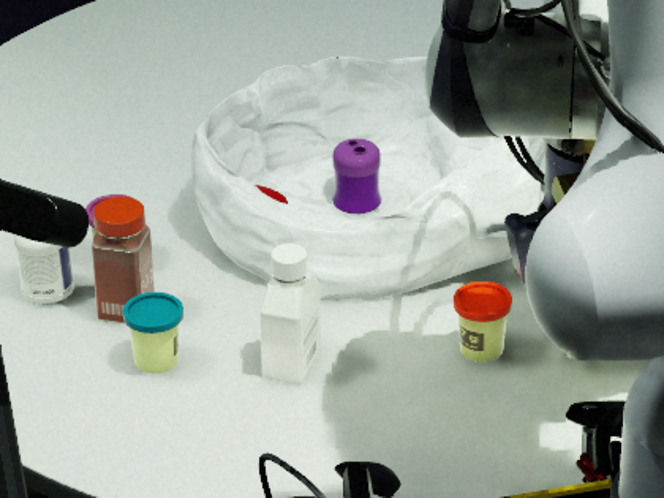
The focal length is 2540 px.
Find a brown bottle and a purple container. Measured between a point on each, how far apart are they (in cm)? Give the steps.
Brown bottle: at (120, 260), depth ~ 218.5 cm
Purple container: at (364, 195), depth ~ 236.6 cm
Gap across the image ~ 20.7 cm
Depth gap = 236.6 - 218.5 = 18.1 cm
Distance = sqrt(gap across the image**2 + depth gap**2) = sqrt(20.7**2 + 18.1**2) = 27.5 cm
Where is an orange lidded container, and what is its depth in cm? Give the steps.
Pixel: (476, 342)
Edges: (460, 338), (504, 338)
Apparent size = 504 - 460 = 44 px
Physical size ~ 3.8 cm
Depth = focal length * physical size / apparent size = 2540 * 3.8 / 44 = 219.4 cm
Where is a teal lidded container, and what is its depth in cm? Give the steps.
Pixel: (149, 354)
Edges: (132, 351), (178, 348)
Apparent size = sqrt((178 - 132)**2 + (351 - 348)**2) = 46 px
Physical size ~ 3.9 cm
Depth = focal length * physical size / apparent size = 2540 * 3.9 / 46 = 215.3 cm
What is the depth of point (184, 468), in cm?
206.3
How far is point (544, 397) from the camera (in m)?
2.152
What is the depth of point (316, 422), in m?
2.116
